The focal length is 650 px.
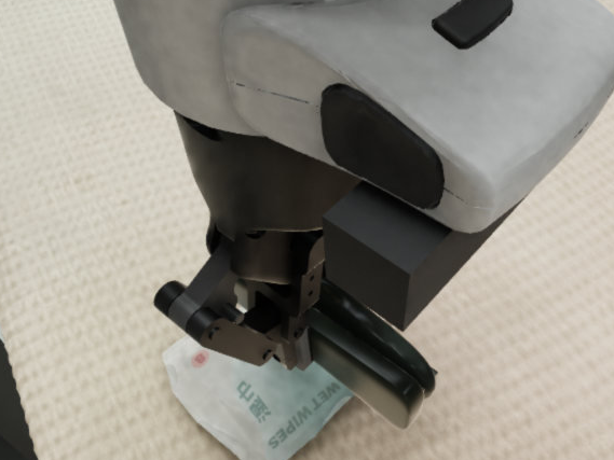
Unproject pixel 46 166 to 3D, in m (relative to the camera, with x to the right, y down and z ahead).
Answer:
(-0.190, -0.046, 0.497)

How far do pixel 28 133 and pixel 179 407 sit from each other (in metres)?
0.269

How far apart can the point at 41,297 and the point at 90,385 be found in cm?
7.5

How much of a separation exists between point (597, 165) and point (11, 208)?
16.69 inches

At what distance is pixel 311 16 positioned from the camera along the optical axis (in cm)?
13.4

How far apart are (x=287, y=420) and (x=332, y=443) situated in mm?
29

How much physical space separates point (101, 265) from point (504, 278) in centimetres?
26.4

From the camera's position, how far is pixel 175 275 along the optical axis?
43.0 cm

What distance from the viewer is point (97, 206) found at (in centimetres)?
47.0

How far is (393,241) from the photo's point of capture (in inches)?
5.62

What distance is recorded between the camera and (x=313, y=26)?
5.24 inches

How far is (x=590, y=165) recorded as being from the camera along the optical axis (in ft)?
1.569

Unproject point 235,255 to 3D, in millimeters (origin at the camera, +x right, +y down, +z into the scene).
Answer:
(-23, 9, 219)

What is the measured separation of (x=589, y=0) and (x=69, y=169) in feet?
1.371

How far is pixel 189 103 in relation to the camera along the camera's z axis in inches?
6.46

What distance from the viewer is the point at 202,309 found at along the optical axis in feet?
0.730

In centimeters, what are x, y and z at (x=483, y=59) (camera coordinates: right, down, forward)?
(3.7, -3.5, 13.6)

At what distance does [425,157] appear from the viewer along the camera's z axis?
13.0 centimetres
